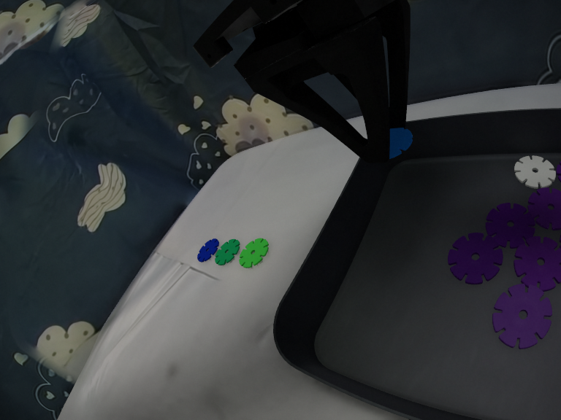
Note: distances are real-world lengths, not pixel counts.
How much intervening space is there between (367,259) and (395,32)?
0.133m

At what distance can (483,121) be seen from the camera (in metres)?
0.133

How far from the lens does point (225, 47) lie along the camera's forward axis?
8.6 centimetres

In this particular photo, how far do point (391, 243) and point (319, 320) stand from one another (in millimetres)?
66

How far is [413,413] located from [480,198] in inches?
5.23

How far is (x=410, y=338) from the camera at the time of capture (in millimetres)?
104

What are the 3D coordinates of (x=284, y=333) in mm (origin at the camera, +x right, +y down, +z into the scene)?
(2, 62, 118)

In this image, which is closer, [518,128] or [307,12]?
[307,12]

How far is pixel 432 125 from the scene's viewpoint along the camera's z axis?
6.40 inches

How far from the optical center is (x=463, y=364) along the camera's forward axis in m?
0.079

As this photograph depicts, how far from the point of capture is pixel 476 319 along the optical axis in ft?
0.292

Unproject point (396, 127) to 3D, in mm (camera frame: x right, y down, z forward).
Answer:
(71, -51, 142)

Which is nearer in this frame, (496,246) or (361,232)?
(496,246)

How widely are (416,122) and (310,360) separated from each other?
0.584 ft

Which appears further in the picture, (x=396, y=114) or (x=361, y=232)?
(x=361, y=232)

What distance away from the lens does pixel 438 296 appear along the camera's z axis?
0.110 metres

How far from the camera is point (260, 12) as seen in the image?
0.062 m
